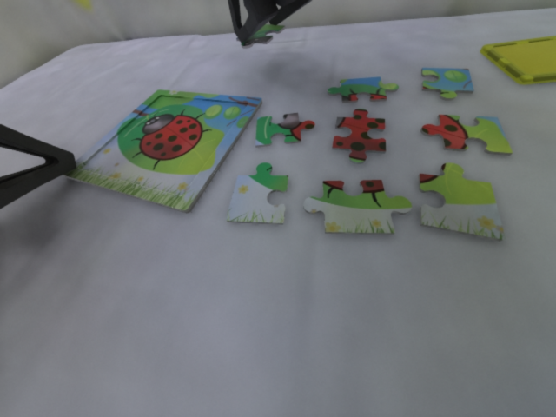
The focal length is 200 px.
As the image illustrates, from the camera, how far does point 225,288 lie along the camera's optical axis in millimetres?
117

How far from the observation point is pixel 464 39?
23.6 cm

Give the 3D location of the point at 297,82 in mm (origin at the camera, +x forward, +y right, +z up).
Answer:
(231, 23, 146)

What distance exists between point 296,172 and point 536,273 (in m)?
0.144

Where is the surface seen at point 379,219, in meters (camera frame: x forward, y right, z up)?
(0.125, 0.064, -0.007)

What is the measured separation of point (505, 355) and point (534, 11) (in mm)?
420

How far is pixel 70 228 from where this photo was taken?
0.513 feet

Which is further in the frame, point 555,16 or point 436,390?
point 555,16

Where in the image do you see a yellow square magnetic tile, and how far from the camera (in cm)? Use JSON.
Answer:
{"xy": [518, 62], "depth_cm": 19.1}

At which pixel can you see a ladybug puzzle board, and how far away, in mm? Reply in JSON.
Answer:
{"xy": [155, 145], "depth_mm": 195}

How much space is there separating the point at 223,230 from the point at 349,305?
90 mm

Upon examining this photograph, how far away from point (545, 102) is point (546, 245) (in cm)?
14.4

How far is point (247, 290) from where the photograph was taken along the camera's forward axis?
0.377 ft

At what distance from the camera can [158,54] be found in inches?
13.14

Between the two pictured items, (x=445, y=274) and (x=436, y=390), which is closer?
(x=436, y=390)

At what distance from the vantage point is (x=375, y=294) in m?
0.106

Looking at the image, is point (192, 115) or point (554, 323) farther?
point (192, 115)

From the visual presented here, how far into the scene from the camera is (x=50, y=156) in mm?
169

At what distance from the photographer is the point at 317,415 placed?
0.084 m
